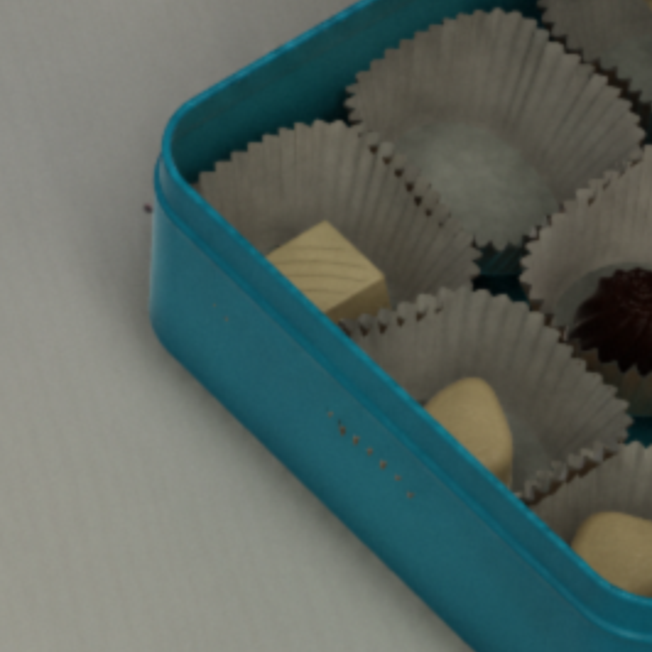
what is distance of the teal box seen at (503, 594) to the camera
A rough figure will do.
In camera coordinates, the teal box seen at (503, 594) has a depth of 39 inches.
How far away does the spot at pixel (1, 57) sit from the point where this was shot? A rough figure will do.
From where the picture was taken, the spot at pixel (1, 57) is about 45 inches away.
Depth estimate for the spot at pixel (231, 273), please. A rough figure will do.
The camera sees the spot at pixel (231, 273) at a depth of 41 inches.
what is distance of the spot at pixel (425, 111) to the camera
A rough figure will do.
From where the picture was taken, the spot at pixel (425, 111) is about 44 inches away.
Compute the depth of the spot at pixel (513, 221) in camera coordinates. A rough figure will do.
Relative to the camera, the spot at pixel (513, 221) sits at a depth of 43 inches.
